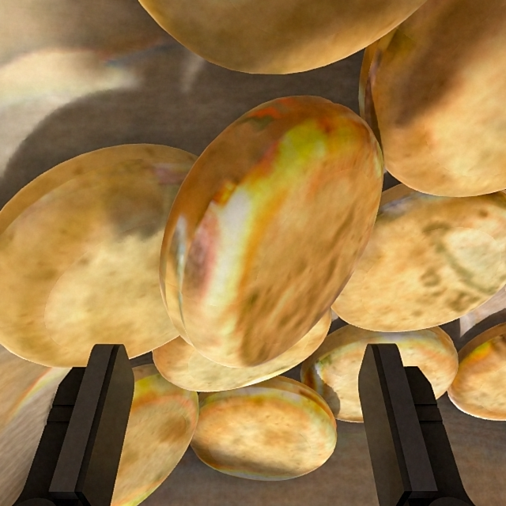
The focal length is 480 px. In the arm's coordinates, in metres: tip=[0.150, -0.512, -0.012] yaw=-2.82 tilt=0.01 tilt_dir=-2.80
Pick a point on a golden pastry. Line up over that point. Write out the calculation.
Golden pastry: at (300, 190)
Where the gripper would land: (246, 313)
Gap right in the picture ≈ 0.015 m
Gap up in the picture ≈ 0.032 m
Picture right, in the arm's axes = (cos(yaw), sin(yaw)) = (cos(-2.82), sin(-2.82)) = (-0.949, -0.316)
Picture up, in the arm's axes = (-sin(yaw), cos(yaw)) = (0.316, -0.949)
Move = gap right × picture right + gap up × picture up = 0.015 × (-0.949, -0.316) + 0.032 × (0.316, -0.949) = (-0.004, -0.035) m
Goal = tip + move = (0.150, -0.512) + (-0.004, -0.035) = (0.146, -0.547) m
Length of the move = √((-0.004)² + (-0.035)²) = 0.035 m
Lined up before the move (within 0.02 m)? 0.035 ≥ 0.02, so no
